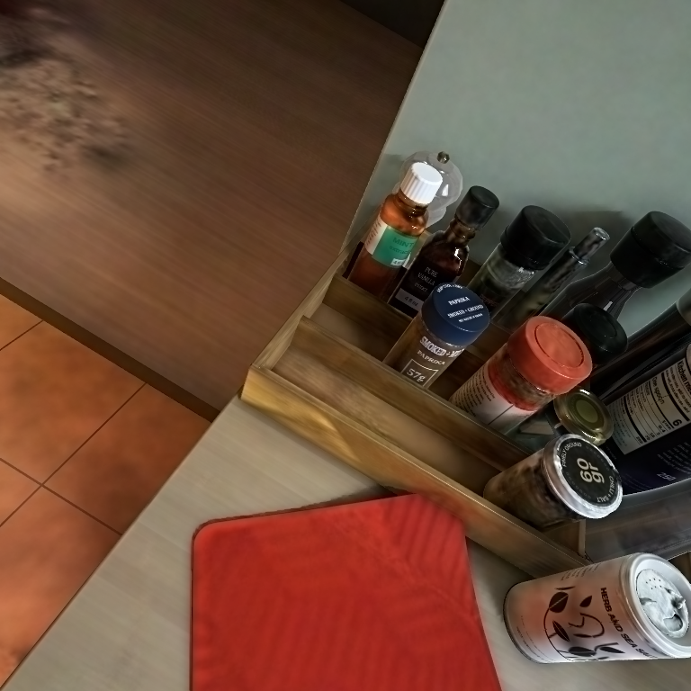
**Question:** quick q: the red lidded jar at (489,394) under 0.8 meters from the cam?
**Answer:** Yes.

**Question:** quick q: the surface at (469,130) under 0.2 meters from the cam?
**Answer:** No.

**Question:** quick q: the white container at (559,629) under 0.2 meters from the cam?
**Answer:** No.

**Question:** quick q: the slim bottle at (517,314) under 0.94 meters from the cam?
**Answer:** Yes.

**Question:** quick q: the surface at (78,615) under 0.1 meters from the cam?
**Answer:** No.

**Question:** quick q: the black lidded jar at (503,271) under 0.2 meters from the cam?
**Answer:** No.

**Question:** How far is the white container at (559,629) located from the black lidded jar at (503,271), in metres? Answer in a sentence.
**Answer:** I'd say 0.276 meters.

